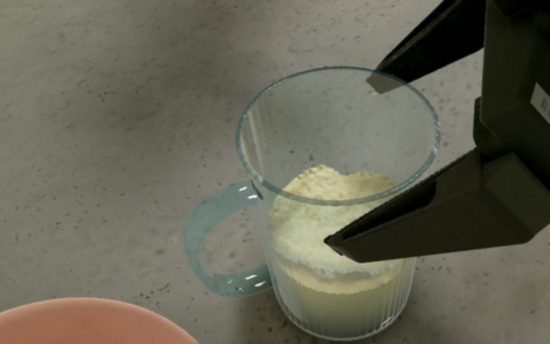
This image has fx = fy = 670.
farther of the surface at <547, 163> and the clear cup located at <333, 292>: clear cup located at <333, 292>
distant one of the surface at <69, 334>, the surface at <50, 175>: surface at <50, 175>
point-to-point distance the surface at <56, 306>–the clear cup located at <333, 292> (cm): 12
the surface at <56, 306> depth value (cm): 27
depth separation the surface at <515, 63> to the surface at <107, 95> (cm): 29
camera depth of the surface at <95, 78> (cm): 49
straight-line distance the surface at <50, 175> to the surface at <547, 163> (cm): 32
